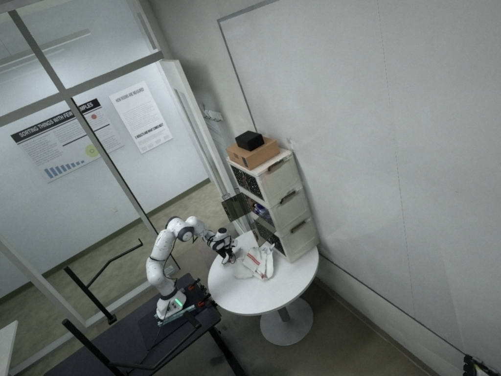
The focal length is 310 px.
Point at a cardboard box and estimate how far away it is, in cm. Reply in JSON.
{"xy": [248, 161], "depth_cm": 197.6}
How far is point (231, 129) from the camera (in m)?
2.818
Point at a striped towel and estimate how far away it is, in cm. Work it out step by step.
Position in the image: (265, 266)
Edges: (260, 279), (269, 254)
Span in the image = sqrt((269 - 260)^2 + (279 - 254)^2) = 27 px
Real span ≈ 20.0 cm
Depth = focal length * real span / span in the image = 310 * 20.0 / 27 = 229.6 cm
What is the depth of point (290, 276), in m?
2.231
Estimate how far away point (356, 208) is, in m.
1.765
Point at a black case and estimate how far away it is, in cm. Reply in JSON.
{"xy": [253, 142], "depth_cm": 199.2}
